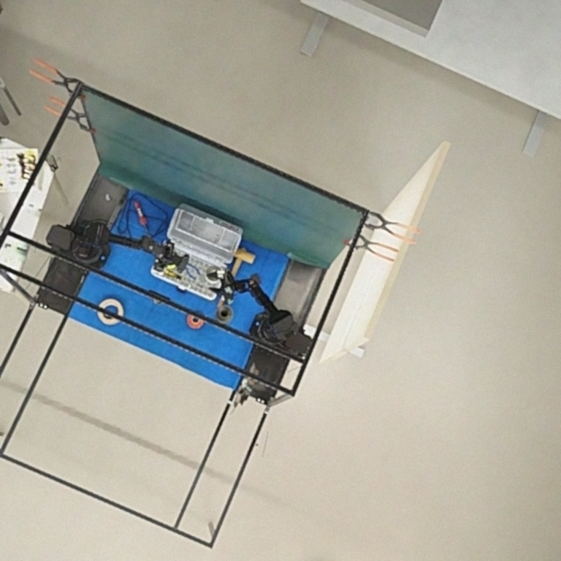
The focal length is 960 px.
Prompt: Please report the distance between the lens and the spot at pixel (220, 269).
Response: 4.30 metres

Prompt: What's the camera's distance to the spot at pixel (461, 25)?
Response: 4.86 metres

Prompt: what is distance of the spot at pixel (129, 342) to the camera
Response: 4.42 metres

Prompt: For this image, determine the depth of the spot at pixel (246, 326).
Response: 4.48 metres

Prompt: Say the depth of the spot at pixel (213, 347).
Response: 4.45 metres

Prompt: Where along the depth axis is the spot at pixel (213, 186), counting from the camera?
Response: 4.08 metres

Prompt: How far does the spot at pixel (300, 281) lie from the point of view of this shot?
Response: 4.54 metres

